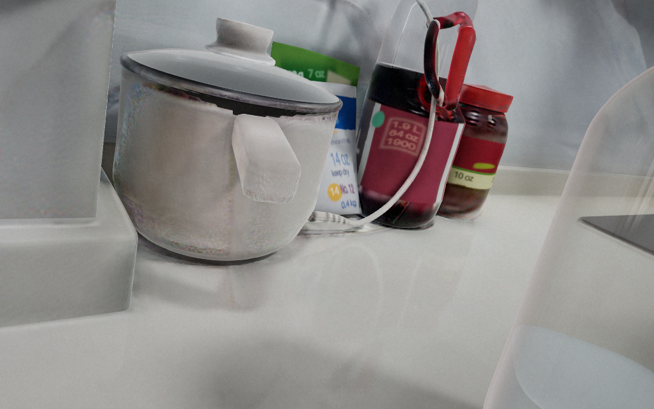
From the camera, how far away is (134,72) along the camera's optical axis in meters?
0.312

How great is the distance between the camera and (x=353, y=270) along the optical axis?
40.1 cm

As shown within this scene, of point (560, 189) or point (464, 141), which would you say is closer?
point (464, 141)

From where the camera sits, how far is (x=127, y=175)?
0.336 meters

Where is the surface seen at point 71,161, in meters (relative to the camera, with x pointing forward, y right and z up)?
(0.262, -0.137, 0.023)

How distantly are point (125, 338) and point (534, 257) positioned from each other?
0.433 m

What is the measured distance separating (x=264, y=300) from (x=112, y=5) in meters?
0.199

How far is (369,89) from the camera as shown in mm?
506

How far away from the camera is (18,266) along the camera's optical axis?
24.6 cm

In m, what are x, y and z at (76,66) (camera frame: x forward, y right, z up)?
(0.245, -0.127, 0.070)

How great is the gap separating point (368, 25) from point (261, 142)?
338 millimetres

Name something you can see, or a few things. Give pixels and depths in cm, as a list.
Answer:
- white cord (334, 218): 44.4 cm
- white lidded pot (221, 173): 31.6 cm

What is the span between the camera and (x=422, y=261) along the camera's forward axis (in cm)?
44.9

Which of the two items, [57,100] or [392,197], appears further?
[392,197]

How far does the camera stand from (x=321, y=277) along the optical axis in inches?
14.84

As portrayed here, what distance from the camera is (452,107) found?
18.02 inches

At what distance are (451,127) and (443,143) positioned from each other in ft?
0.060
